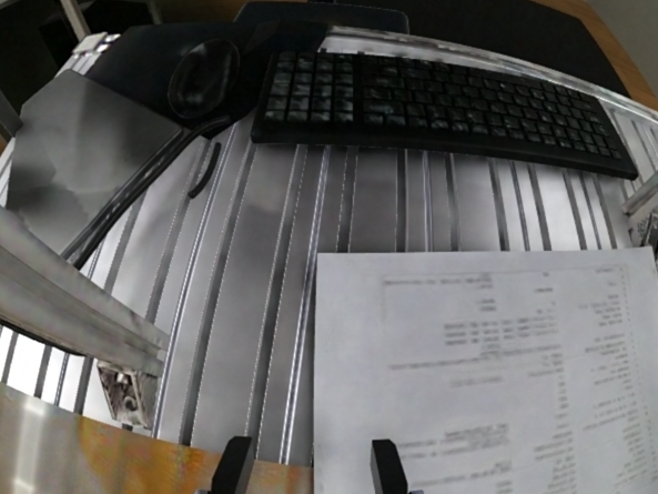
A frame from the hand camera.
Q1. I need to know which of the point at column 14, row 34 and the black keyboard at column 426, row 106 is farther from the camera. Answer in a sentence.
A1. It would be the point at column 14, row 34.

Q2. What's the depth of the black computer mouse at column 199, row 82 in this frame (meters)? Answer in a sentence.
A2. It's about 0.277 meters away.

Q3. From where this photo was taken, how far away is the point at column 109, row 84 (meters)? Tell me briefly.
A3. Maybe 0.325 meters.

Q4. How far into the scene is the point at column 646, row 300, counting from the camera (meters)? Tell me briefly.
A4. 0.227 meters from the camera.

